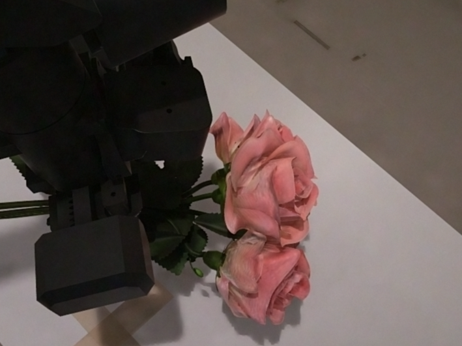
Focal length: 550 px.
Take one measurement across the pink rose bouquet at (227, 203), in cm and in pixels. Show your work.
True size ≈ 15.4 cm
Endpoints: (217, 118), (241, 317)
Size in the image = sqrt((241 - 217)^2 + (317 - 118)^2) = 200 px
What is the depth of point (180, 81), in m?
0.314
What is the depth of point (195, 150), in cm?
31.4
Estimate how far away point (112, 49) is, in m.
0.244
